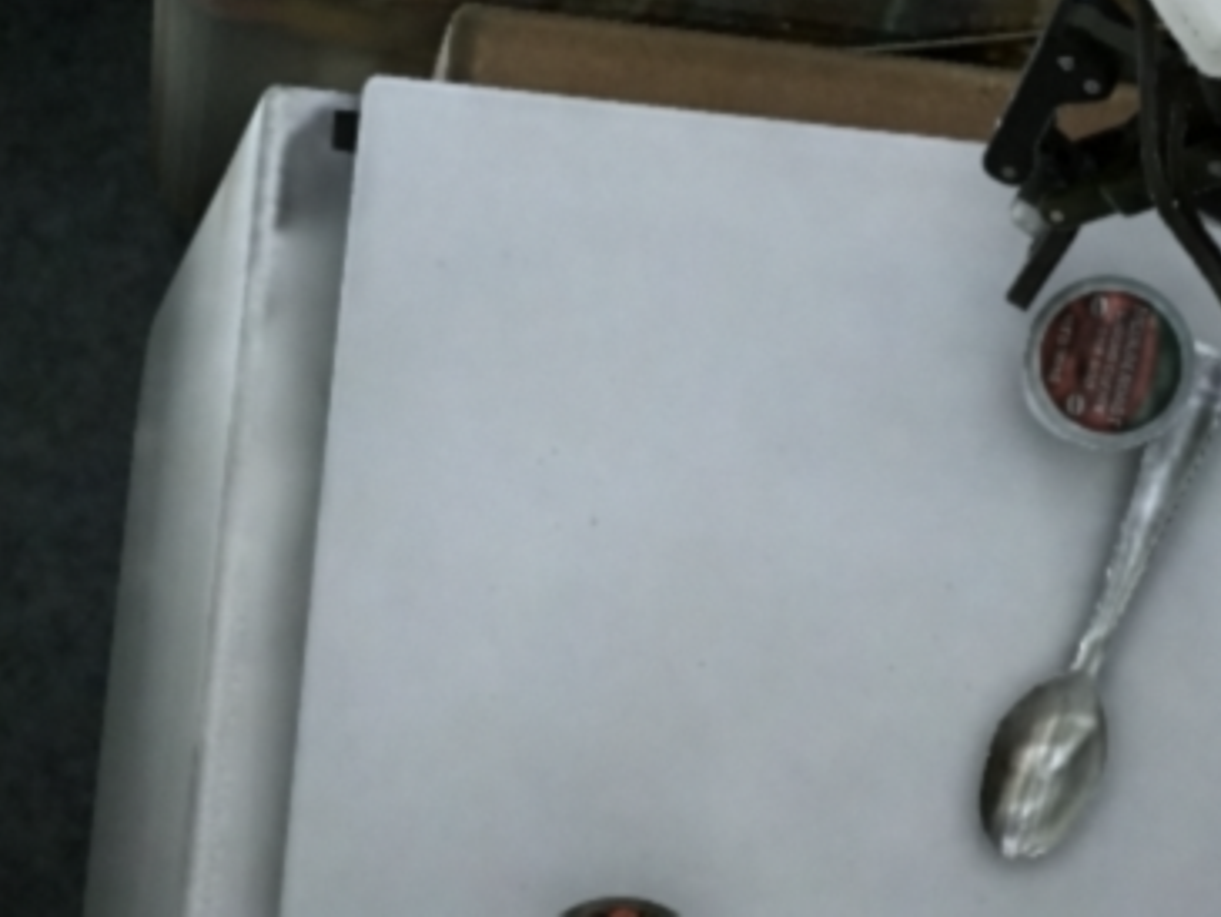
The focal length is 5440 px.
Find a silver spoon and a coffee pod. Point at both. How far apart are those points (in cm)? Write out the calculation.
Silver spoon: at (1052, 784), depth ≈ 156.5 cm
Coffee pod: at (1135, 353), depth ≈ 154.2 cm
Difference across the image ≈ 12.7 cm
Depth difference = 156.5 - 154.2 = 2.3 cm
Straight-line distance = sqrt(difference across the image^2 + depth difference^2) = sqrt(12.7^2 + 2.3^2) = 12.9 cm
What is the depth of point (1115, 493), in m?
1.582
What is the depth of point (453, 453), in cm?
156.0
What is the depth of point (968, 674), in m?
1.569
